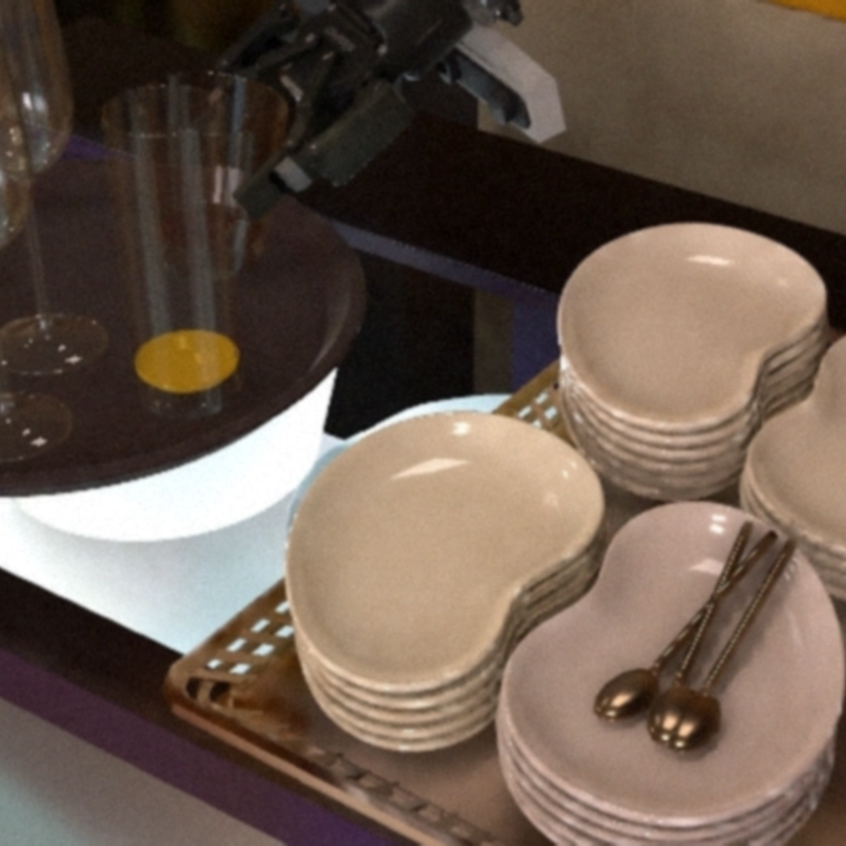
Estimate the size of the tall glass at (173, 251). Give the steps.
Real size ≈ 17.3 cm
Opposite edges: (160, 84), (187, 418)
Size in pixels = √((187 - 160)² + (418 - 84)²) = 335 px
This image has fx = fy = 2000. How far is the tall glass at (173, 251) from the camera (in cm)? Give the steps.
Distance from the camera = focal length · real size / size in pixels = 2000 · 17.3 / 335 = 103.3 cm
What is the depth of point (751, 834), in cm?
77.1
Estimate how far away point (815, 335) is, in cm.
102.1
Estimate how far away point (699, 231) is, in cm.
109.9
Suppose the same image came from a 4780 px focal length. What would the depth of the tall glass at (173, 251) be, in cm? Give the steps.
Distance from the camera = focal length · real size / size in pixels = 4780 · 17.3 / 335 = 246.8 cm
